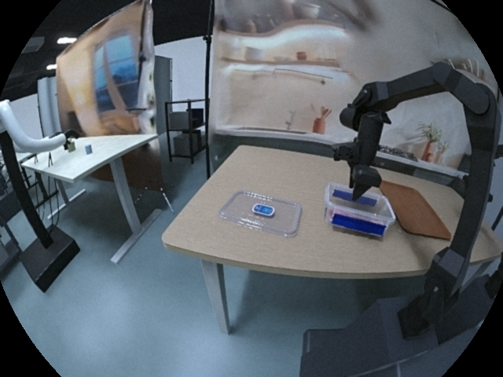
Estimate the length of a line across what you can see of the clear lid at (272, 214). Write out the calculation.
Real size ~ 20.5 cm
Edges: (226, 201), (300, 222)
Size in the image = sqrt((300 - 226)**2 + (222 - 201)**2) = 77 px
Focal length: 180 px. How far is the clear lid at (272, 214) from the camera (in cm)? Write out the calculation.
Distance = focal length * real size / size in the image = 180 * 20.5 / 77 = 47.9 cm
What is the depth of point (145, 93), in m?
1.21
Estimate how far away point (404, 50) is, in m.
0.54
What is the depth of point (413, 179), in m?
0.82
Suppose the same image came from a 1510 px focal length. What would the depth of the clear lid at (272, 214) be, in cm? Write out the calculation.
Distance = focal length * real size / size in the image = 1510 * 20.5 / 77 = 402.0 cm
